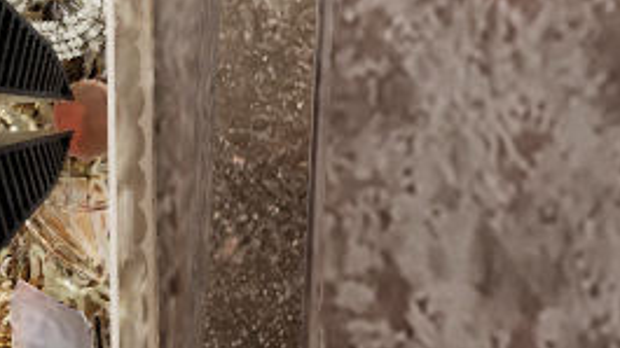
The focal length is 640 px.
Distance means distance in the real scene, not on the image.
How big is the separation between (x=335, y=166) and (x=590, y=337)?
0.259 feet

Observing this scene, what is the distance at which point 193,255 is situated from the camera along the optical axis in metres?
0.202

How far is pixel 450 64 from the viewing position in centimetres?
17.5

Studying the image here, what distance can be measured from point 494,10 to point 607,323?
0.086 metres

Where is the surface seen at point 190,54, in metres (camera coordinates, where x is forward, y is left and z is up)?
(0.189, 0.036, 0.036)

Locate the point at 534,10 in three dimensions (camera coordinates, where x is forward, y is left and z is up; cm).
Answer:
(16.9, -6.0, 4.4)

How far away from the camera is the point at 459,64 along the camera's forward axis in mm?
174

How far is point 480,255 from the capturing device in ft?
0.591

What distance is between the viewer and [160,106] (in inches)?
7.58

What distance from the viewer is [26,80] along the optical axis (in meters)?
0.150

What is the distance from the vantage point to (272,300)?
688 mm

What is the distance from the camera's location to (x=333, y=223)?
18.7cm

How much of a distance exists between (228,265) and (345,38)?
53.7 centimetres

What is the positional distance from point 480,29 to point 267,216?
1.708 feet
